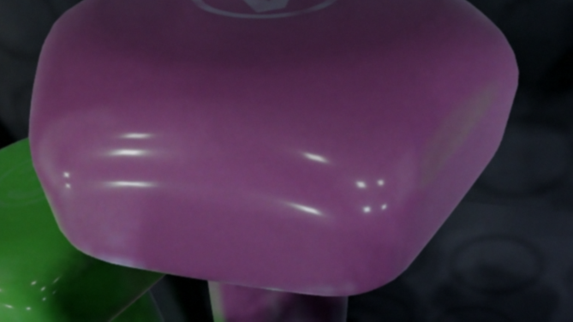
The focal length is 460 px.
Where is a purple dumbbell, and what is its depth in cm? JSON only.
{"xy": [402, 94], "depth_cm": 4.9}
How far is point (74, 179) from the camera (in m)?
0.050
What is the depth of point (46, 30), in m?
0.126
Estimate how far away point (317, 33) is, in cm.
5.6
